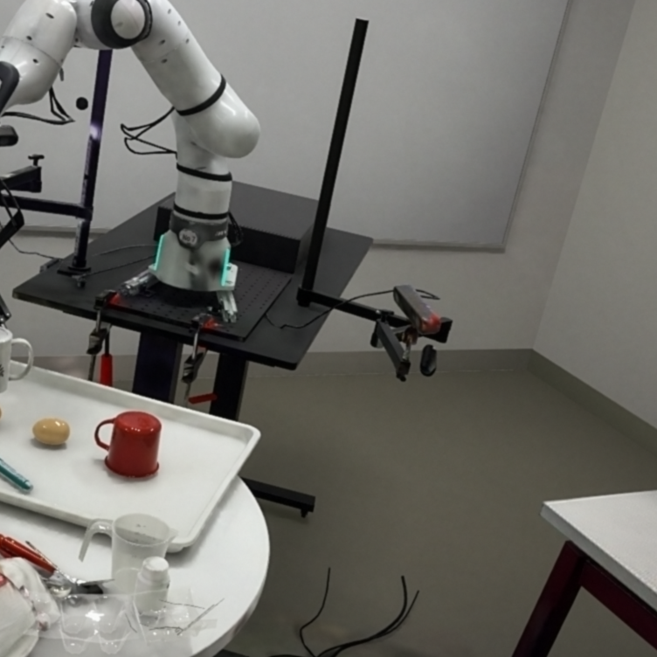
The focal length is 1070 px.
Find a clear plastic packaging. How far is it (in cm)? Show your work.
Position in the image: (83, 612)
Endpoints: (33, 623), (203, 616)
Size in pixels = √((203 - 33)² + (623 - 616)²) = 170 px
Actual size ≈ 21.6 cm
Distance from the camera = focal length · actual size / size in pixels = 1070 · 21.6 / 170 = 136.0 cm
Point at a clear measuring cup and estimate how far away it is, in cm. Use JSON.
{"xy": [149, 530], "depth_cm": 152.5}
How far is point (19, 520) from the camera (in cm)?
160.9
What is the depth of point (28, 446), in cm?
181.0
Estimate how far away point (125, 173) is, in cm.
356.6
